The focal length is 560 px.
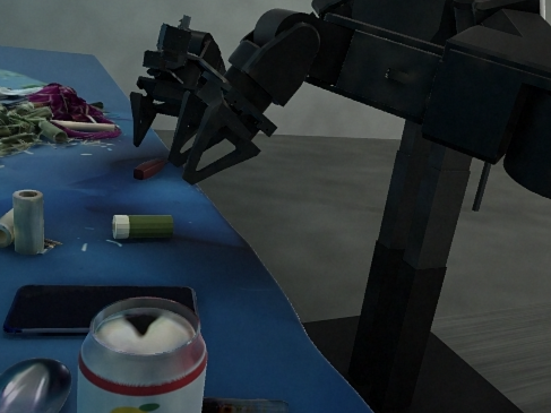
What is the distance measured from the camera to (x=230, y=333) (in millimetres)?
500

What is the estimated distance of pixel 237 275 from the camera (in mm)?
605

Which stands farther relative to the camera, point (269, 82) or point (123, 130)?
point (123, 130)

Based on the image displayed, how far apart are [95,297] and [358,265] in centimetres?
205.7

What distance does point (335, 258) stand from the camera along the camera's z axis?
2530 mm

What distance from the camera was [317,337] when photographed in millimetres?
1469

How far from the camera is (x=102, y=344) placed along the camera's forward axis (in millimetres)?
274

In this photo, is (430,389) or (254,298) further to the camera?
(430,389)

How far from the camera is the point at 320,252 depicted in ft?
8.42

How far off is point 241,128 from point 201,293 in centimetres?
16.7

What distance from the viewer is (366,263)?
8.292 feet

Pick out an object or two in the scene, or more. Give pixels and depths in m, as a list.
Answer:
- curved purple band (97, 136): 1.018 m
- glossy oval gadget (0, 412): 0.348 m
- short green bamboo tube (146, 226): 0.649 m
- upright bamboo tube (31, 207): 0.569 m

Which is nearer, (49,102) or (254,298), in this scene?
(254,298)

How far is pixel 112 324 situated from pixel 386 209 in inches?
37.34

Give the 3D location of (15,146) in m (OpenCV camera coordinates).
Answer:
(-0.406, -0.094, 0.899)

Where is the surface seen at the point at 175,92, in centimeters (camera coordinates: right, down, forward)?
(-15.0, -17.3, 86.1)

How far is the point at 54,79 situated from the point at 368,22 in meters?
0.90

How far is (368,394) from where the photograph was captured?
1.27m
